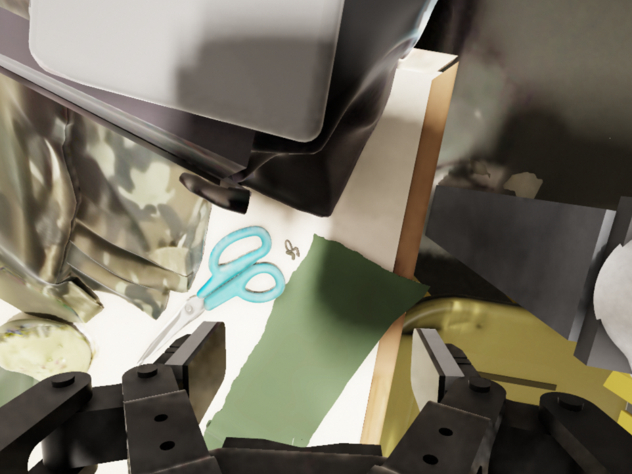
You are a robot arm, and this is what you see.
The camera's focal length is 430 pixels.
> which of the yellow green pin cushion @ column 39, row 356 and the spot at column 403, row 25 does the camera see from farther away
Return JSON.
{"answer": "yellow green pin cushion @ column 39, row 356"}
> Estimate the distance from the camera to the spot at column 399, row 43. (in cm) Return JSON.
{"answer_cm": 35}
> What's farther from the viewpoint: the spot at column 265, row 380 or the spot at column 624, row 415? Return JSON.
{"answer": "spot at column 624, row 415"}
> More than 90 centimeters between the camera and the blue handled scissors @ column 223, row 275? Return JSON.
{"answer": false}
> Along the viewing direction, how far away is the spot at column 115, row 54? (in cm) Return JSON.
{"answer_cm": 21}
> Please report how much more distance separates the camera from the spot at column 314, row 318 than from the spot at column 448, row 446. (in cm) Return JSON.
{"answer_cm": 39}
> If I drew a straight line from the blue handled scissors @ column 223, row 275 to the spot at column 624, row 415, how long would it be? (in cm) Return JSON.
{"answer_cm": 75}
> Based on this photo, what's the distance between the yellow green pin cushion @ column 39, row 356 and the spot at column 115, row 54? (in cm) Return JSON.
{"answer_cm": 37}
